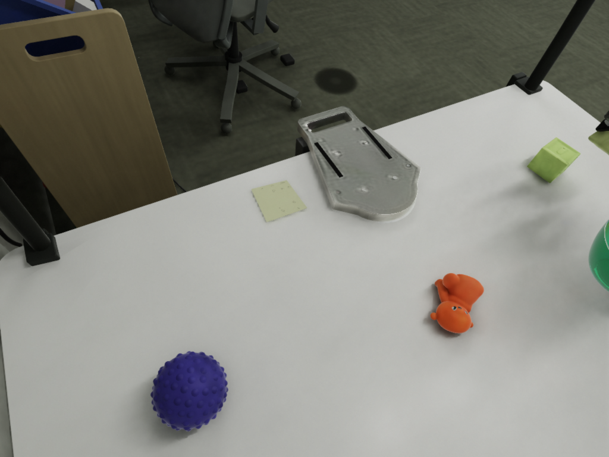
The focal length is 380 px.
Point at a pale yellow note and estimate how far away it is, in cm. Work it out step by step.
Location: (270, 200)
Edge pixels: (258, 205), (296, 192)
Apparent span = sqrt((296 - 258)^2 + (205 - 192)^2) = 40 px
Real span: about 7.3 cm
Depth = focal length * real span / apparent span = 380 * 7.3 / 40 = 69.3 cm
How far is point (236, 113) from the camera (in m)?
1.888
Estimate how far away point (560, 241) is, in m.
0.684
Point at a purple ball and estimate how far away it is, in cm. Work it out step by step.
Location: (182, 388)
Edge pixels: (170, 360), (209, 421)
Apparent span = sqrt((209 - 170)^2 + (421 - 360)^2) = 72 px
Real span: about 8.2 cm
Depth = focal length * real span / apparent span = 380 * 8.2 / 72 = 43.3 cm
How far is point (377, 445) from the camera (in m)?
0.483
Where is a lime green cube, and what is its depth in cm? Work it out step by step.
Location: (548, 167)
Edge pixels: (541, 148), (564, 170)
Apparent span = sqrt((564 - 541)^2 + (170 - 148)^2) = 32 px
Real span: about 6.3 cm
Depth = focal length * real span / apparent span = 380 * 6.3 / 32 = 74.8 cm
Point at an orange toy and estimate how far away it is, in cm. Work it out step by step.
Location: (454, 297)
Edge pixels: (446, 329), (463, 274)
Apparent span = sqrt((463 - 446)^2 + (329 - 274)^2) = 58 px
Real span: about 8.6 cm
Depth = focal length * real span / apparent span = 380 * 8.6 / 58 = 56.3 cm
